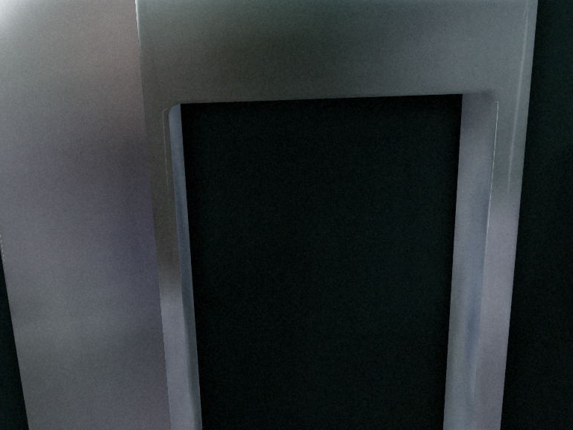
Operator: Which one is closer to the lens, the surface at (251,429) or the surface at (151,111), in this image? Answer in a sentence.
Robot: Between the surface at (251,429) and the surface at (151,111), the lens is nearest to the surface at (151,111).
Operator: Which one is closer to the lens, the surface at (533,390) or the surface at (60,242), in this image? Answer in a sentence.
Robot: Between the surface at (533,390) and the surface at (60,242), the lens is nearest to the surface at (60,242).
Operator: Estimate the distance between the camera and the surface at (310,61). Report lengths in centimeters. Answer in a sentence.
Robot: The image puts the surface at (310,61) at a depth of 7.0 centimeters.
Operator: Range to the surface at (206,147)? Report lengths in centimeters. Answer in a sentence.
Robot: Looking through the camera, the surface at (206,147) is about 8.7 centimeters away.
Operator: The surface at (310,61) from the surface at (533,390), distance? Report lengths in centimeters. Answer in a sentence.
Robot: The distance of the surface at (310,61) from the surface at (533,390) is about 6.1 centimeters.
